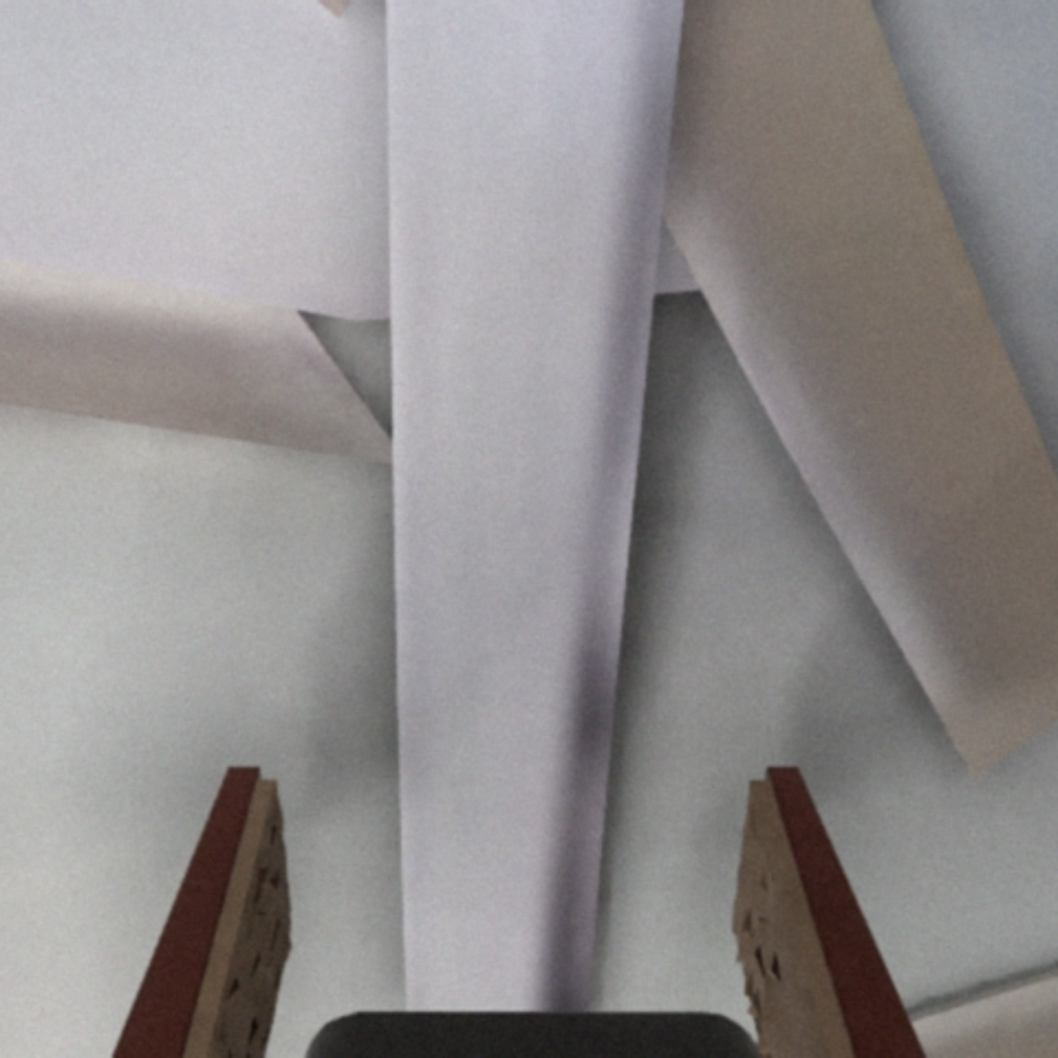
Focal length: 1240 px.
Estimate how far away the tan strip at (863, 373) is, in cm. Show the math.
True size ≈ 2.5 cm
Edges: (767, 412), (993, 323)
Size in pixels = sqrt((993 - 767)^2 + (412 - 323)^2) = 243 px
Depth = focal length * true size / size in pixels = 1240 * 2.5 / 243 = 12.8 cm
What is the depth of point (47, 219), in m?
0.12
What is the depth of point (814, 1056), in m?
0.11
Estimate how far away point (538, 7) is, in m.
0.11
